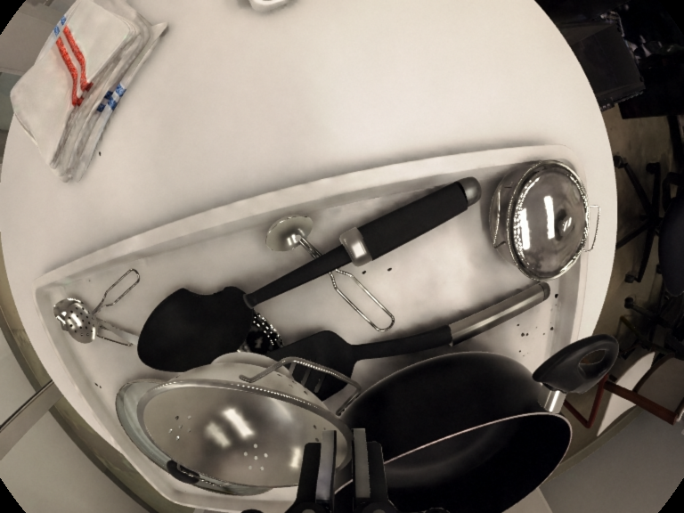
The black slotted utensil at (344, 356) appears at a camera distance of 9.5 inches.
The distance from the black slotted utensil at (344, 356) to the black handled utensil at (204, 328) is 5.1 inches.
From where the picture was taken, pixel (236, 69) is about 7.2 inches away.
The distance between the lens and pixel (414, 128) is 7.8 inches.
